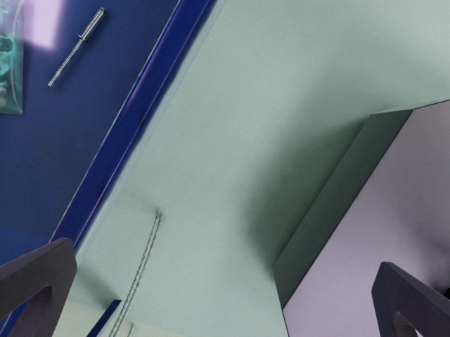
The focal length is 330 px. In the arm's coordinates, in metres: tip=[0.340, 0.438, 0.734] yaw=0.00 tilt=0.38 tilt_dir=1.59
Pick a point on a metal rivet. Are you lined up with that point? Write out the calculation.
Metal rivet: at (100, 12)
Going straight down, the gripper lands at: (236, 146)
Error right in the picture ≈ -0.071 m
Error up in the picture ≈ 0.098 m
Picture right, in the arm's axes = (cos(yaw), sin(yaw)) = (cos(0.00), sin(0.00)) = (1.000, 0.000)
Picture up, in the arm's axes = (-sin(yaw), cos(yaw)) = (0.000, 1.000)
Move = error right × picture right + error up × picture up = -0.071 × (1.000, 0.000) + 0.098 × (0.000, 1.000) = (-0.071, 0.098) m
New position = tip + move = (0.340, 0.438) + (-0.071, 0.098) = (0.269, 0.536) m
Length of the move = √((-0.071)² + 0.098²) = 0.121 m
Lined up (within 0.02 m)? 0.121 ≥ 0.02, so no
